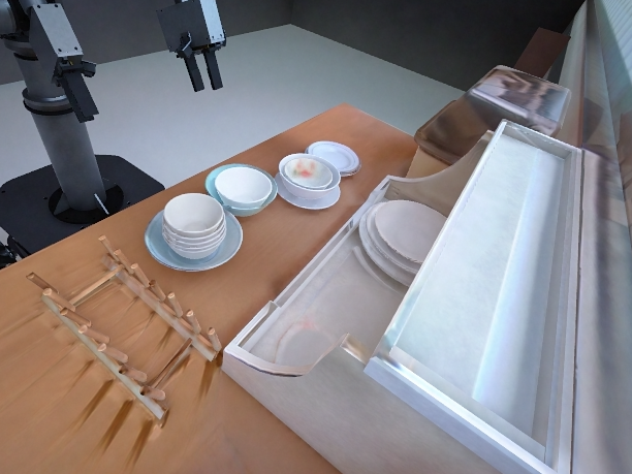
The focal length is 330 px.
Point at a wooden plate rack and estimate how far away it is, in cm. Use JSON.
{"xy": [154, 301], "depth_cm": 52.8}
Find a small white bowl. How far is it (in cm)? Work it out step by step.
Position in the image: (189, 208)
Edges: (163, 215), (222, 215)
Apparent size = 222 - 163 = 59 px
Real size ≈ 9.6 cm
Distance = focal length · real size / apparent size = 330 · 9.6 / 59 = 53.7 cm
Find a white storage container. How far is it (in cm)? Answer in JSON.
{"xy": [382, 396], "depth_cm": 27.0}
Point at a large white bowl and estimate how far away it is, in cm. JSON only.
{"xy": [294, 190], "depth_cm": 72.3}
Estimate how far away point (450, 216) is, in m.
0.369
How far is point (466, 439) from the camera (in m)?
0.226
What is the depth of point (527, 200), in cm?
45.4
